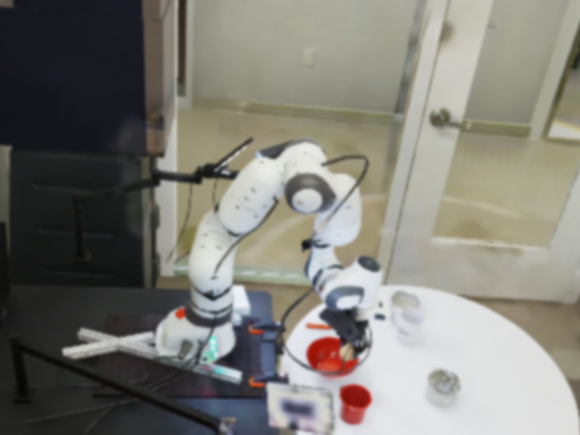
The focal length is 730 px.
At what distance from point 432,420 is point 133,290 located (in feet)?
3.247

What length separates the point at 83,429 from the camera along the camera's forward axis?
1858mm

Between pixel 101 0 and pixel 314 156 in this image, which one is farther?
pixel 101 0

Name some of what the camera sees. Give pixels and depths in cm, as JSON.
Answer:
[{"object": "red cup", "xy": [358, 399], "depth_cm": 212.7}, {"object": "white mug", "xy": [404, 334], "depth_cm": 234.2}, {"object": "dark panel", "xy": [6, 91], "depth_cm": 262.3}]

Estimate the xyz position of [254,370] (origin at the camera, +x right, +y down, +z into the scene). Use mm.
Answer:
(-100, 431, 2051)

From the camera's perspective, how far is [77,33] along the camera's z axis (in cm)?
249.9

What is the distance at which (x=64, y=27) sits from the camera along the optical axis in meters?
2.487

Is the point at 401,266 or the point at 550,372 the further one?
the point at 401,266

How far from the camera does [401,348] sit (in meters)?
2.355

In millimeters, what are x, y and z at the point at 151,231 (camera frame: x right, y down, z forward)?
(-617, 64, 3261)

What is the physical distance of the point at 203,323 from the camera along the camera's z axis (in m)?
1.956

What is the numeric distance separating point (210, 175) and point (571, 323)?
2.212m

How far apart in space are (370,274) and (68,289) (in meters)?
0.962

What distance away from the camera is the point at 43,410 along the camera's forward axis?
1896 mm

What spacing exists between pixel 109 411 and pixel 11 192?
1281 mm

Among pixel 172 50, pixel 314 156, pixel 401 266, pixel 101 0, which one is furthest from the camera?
pixel 401 266

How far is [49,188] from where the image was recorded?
2852mm

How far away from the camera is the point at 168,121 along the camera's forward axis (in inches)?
111.59
